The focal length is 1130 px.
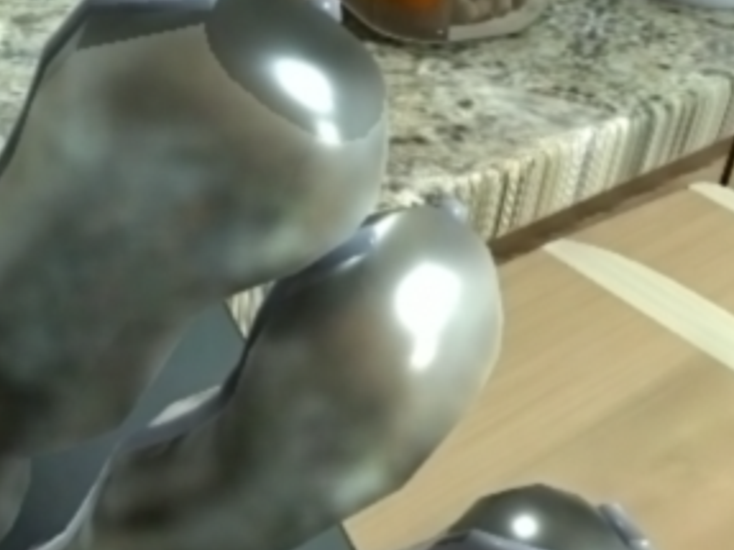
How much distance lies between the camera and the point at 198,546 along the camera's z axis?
0.110m

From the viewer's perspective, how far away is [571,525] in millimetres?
94

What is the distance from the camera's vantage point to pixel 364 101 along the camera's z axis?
0.262 ft

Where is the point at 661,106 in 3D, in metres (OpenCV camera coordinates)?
(0.146, -0.083, 0.569)

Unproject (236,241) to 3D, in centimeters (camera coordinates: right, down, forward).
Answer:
(-0.9, -0.2, 8.0)

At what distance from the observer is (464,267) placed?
0.093 metres

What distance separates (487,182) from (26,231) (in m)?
0.413

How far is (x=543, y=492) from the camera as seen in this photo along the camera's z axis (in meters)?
0.099

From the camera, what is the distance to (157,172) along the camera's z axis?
3.03 inches

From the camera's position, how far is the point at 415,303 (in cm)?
8.9

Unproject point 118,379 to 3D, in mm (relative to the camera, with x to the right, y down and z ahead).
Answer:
(-24, 10, 107)

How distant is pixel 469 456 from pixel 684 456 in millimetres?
95

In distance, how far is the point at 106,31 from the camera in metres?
0.078

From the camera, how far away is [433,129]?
522 mm
